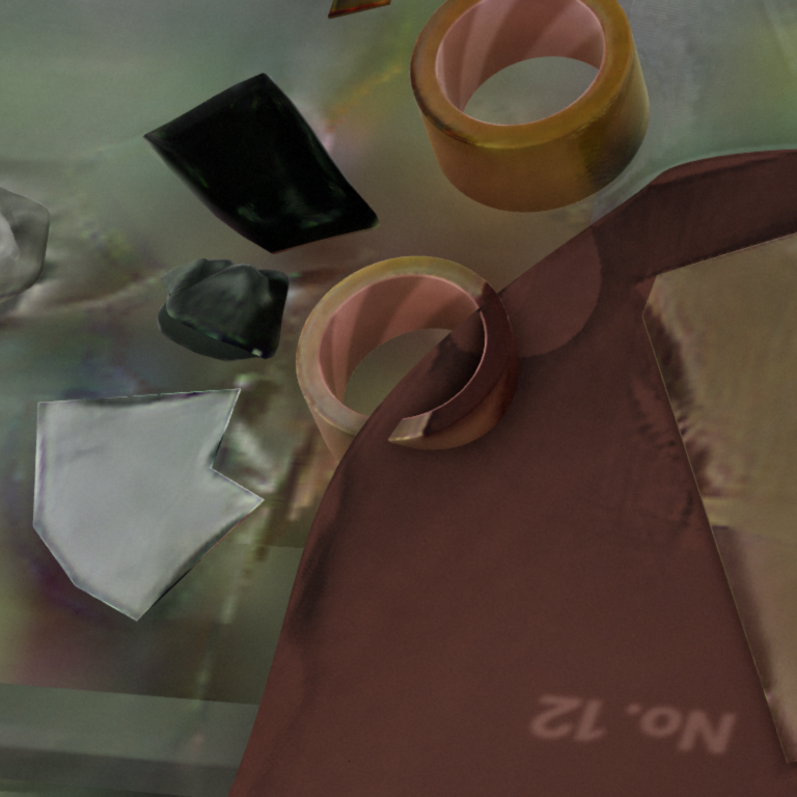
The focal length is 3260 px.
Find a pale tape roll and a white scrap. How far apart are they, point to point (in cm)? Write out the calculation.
Pale tape roll: at (428, 302), depth: about 151.2 cm
White scrap: at (126, 464), depth: about 152.8 cm
Gap in the image plane: about 16.0 cm
Depth gap = 152.8 - 151.2 = 1.6 cm
Distance = sqrt(gap in the image plane^2 + depth gap^2) = sqrt(16.0^2 + 1.6^2) = 16.1 cm
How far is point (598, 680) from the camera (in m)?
1.412
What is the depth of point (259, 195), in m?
1.554
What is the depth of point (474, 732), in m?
1.412
